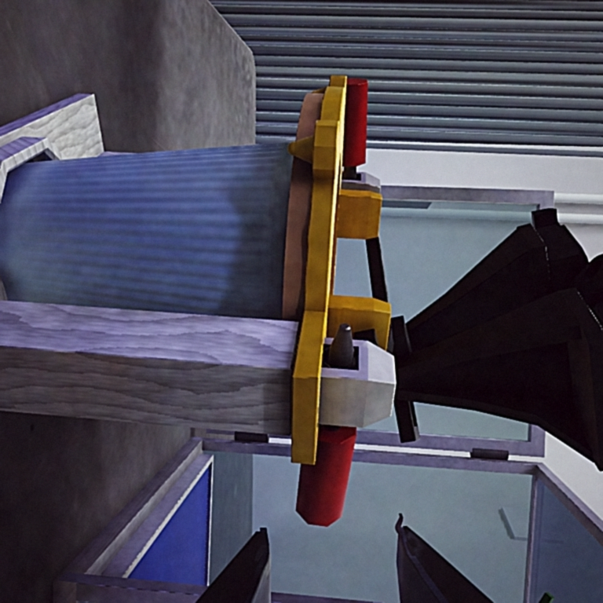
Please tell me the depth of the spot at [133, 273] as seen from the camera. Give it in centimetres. 16.8 cm
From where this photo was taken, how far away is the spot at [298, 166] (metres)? 0.145 m
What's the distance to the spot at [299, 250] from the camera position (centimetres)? 14.1 cm
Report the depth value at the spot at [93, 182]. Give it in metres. 0.175 m
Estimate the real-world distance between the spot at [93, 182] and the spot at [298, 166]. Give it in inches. 2.9 in
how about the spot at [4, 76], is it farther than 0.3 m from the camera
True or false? False
